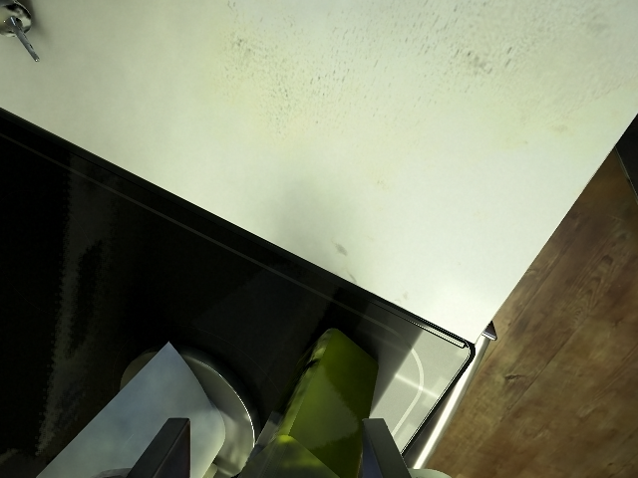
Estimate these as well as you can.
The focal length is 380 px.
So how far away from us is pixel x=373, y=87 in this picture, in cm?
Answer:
27.5 cm.
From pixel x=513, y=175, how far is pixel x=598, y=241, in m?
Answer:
Straight line: 1.046 m.
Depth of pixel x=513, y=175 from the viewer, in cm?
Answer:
Roughly 26.8 cm.
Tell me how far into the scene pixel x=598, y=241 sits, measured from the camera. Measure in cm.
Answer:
The camera is 109.8 cm from pixel x=598, y=241.
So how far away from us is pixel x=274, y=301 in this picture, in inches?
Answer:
It's roughly 13.8 in from the lens.
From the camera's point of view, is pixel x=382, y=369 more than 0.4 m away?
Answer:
No
